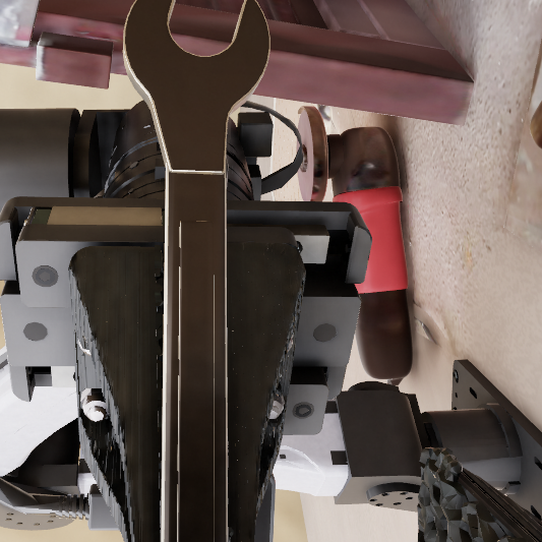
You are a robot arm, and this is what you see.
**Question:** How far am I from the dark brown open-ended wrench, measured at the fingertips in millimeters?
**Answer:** ~43 millimeters

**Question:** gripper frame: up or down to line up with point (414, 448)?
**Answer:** down

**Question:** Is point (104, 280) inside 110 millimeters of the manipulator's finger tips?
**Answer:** yes

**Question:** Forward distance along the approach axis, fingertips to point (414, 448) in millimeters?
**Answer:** ~303 millimeters

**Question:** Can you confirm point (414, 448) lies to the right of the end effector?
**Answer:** yes

